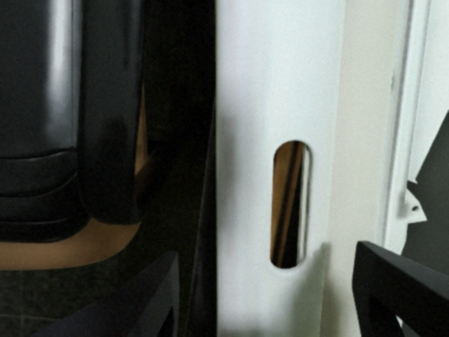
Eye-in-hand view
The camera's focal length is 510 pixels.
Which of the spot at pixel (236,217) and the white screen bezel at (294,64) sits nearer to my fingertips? The spot at pixel (236,217).
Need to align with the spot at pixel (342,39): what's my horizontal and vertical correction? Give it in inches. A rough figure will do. Right 1 inch / up 2 inches.
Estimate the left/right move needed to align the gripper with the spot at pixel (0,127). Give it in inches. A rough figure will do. Left 5 inches.
